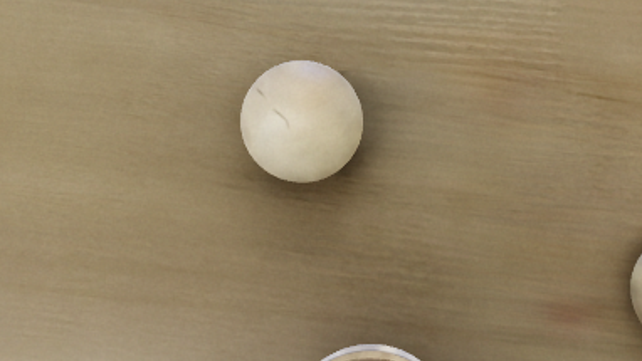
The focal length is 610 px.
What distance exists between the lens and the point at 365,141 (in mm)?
227

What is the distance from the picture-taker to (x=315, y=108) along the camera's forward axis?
18.8cm

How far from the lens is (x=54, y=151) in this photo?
0.237 m

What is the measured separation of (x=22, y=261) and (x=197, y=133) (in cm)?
7.6

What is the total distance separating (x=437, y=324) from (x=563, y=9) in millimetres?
131

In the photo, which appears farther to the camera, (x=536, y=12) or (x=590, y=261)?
(x=536, y=12)

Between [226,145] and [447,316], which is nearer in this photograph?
[447,316]

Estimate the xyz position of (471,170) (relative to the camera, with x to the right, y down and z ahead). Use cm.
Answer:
(5.6, -0.4, 22.1)

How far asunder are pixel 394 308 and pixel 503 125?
0.258 ft

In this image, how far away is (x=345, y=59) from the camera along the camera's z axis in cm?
23.4

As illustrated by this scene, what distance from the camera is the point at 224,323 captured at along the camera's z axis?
217mm

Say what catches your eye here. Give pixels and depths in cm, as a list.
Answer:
- wooden sphere [294,121]: 18.8 cm

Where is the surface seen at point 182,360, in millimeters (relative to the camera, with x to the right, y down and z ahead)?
(-47, 62, 216)

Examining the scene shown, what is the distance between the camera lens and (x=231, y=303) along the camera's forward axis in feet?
0.716

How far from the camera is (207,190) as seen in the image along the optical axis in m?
0.228

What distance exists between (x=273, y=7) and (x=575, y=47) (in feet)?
0.393

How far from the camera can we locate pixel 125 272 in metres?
0.224
